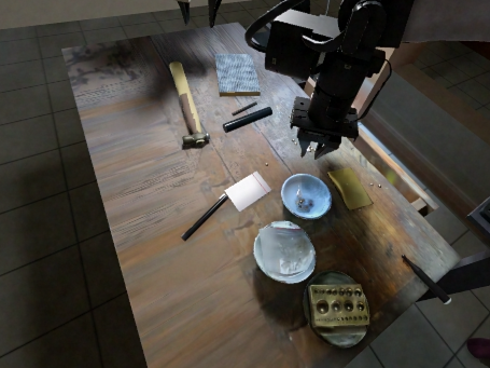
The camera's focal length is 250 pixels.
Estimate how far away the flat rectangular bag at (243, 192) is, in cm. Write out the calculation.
Real span ≈ 7.4 cm
Edge pixels: (231, 201), (263, 180)
Span in pixels = √((263 - 231)² + (201 - 180)²) = 38 px
Depth = focal length × real span / span in pixels = 250 × 7.4 / 38 = 48.7 cm
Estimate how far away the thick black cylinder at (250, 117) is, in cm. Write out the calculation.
Real span ≈ 12.3 cm
Edge pixels: (223, 129), (272, 109)
Span in pixels = √((272 - 223)² + (129 - 109)²) = 53 px
Depth = focal length × real span / span in pixels = 250 × 12.3 / 53 = 58.0 cm
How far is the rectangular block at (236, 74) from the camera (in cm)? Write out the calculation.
Real span ≈ 9.9 cm
Edge pixels: (217, 75), (256, 74)
Span in pixels = √((256 - 217)² + (75 - 74)²) = 39 px
Depth = focal length × real span / span in pixels = 250 × 9.9 / 39 = 63.5 cm
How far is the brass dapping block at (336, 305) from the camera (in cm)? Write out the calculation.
Real span ≈ 8.1 cm
Edge pixels: (310, 306), (365, 304)
Span in pixels = √((365 - 310)² + (306 - 304)²) = 55 px
Depth = focal length × real span / span in pixels = 250 × 8.1 / 55 = 36.8 cm
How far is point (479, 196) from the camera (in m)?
1.273
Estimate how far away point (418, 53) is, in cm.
146.0
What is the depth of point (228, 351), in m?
0.330
